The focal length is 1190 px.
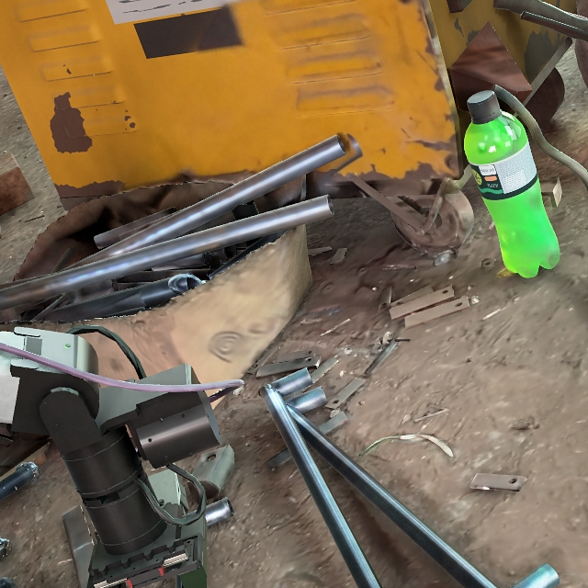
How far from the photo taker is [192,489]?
1.209 meters

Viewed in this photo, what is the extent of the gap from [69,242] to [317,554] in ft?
2.349

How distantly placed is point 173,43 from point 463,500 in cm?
68.5

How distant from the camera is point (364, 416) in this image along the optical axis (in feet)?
4.018

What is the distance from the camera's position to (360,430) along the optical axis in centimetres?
120.5

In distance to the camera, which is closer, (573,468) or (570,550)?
(570,550)

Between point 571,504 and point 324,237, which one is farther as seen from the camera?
point 324,237

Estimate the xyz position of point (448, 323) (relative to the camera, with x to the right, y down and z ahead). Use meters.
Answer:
(0.171, 0.033, 1.309)

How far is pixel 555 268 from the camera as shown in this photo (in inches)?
51.95

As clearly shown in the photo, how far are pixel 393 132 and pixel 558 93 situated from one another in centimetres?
37.1

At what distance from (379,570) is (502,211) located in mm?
444

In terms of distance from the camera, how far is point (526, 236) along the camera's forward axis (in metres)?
1.292

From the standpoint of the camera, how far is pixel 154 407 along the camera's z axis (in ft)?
3.124

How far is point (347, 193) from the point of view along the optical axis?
142.1cm

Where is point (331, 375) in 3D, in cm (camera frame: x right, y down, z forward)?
(4.1, 9.0, 131.0)

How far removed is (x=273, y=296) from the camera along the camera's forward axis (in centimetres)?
139.2

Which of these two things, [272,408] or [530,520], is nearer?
[530,520]
